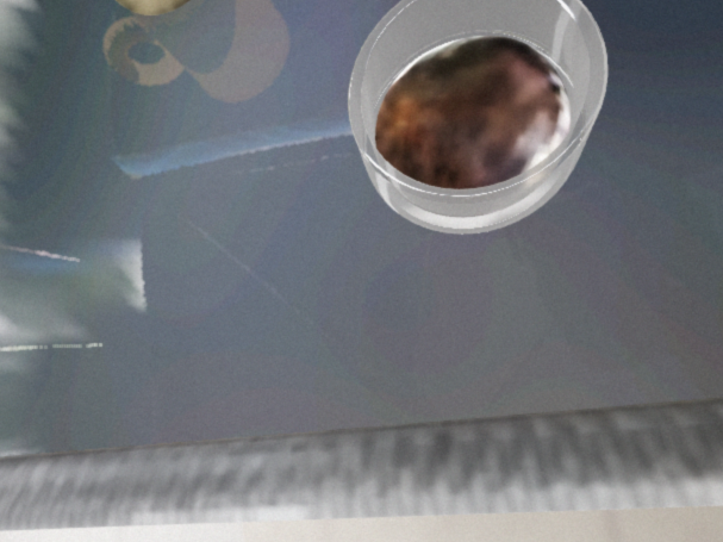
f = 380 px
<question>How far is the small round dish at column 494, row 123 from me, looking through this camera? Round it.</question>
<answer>18 cm</answer>
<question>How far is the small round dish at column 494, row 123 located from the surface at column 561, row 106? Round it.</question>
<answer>3 cm</answer>
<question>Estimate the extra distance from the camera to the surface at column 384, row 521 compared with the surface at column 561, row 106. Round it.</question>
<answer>65 cm</answer>
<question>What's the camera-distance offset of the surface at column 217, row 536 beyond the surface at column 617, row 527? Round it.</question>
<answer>21 cm</answer>
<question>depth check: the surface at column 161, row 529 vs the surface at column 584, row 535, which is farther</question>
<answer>the surface at column 161, row 529</answer>
